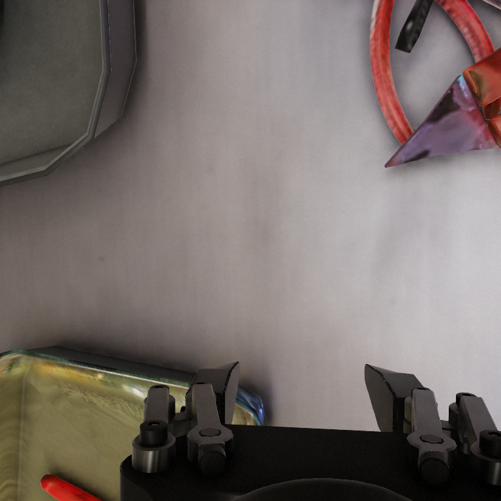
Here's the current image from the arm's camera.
how far forward must the claw go to be level with pixel (32, 23)
A. 408 millimeters B. 89 millimeters C. 191 millimeters
B
how far forward must the claw go to be level with pixel (39, 496)
A. 13 millimeters B. 26 millimeters C. 53 millimeters D. 108 millimeters
D
how far forward must the claw go to be level with pixel (311, 106)
A. 96 millimeters B. 48 millimeters C. 191 millimeters
B
Operator here: in the gripper camera, should I jog up or down to aim at pixel (39, 496)?
A. up B. down
B
